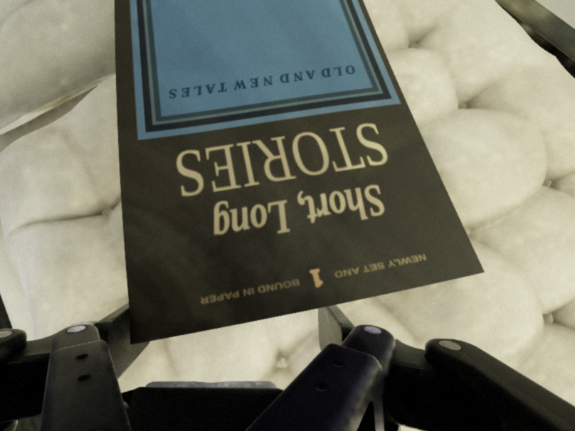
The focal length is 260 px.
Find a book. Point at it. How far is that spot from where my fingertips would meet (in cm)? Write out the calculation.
Where the fingertips would meet: pixel (235, 313), depth ≈ 13.2 cm
Book: pixel (240, 40), depth ≈ 14.2 cm
Forward = object depth - fingertip depth = 14.2 - 13.2 = 1.0 cm
Right of the fingertips ≈ 0.2 cm
Down from the fingertips ≈ -14.5 cm
Straight-line distance = √(forward² + right² + down²) = √(1.0² + 0.2² + (-14.5)²) = 14.5 cm
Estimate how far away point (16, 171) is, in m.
0.166
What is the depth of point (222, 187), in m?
0.116
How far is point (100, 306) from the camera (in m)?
0.142
